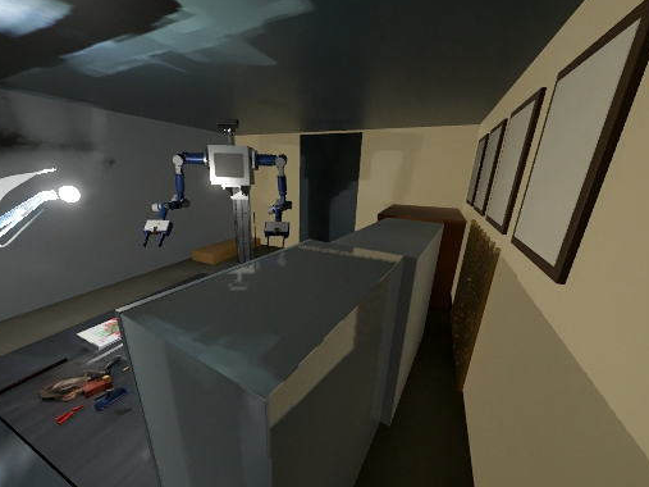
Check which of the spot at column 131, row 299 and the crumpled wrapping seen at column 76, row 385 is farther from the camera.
The spot at column 131, row 299
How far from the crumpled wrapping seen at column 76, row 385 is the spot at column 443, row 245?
About 9.2 ft
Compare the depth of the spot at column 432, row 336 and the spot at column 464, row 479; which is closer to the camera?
The spot at column 464, row 479
